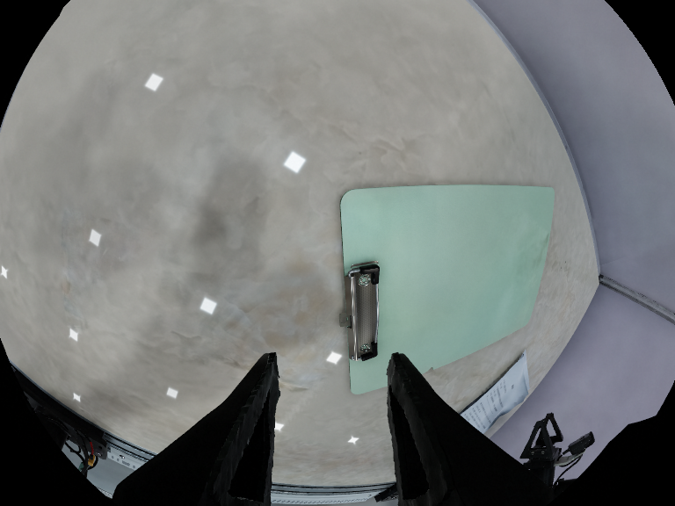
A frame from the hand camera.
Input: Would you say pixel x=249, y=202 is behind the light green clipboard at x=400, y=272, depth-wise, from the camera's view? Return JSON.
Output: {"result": false}
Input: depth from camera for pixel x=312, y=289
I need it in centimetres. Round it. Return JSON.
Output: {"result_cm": 20}
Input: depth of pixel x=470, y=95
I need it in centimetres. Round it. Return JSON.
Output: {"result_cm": 19}
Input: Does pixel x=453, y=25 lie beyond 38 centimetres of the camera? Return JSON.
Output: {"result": false}
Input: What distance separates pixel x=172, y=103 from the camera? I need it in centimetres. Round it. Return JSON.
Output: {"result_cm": 13}
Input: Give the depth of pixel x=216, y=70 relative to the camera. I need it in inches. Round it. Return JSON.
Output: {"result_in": 5}
